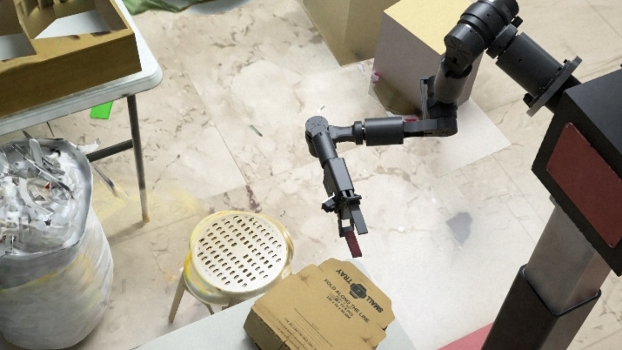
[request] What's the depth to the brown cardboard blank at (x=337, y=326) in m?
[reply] 1.98 meters
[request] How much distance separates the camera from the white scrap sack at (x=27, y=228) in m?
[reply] 2.37 meters
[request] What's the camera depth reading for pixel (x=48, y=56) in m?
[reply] 2.40 meters
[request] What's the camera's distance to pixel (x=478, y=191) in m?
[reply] 3.37 meters
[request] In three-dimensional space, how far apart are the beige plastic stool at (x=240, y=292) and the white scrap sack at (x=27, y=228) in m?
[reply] 0.58 meters
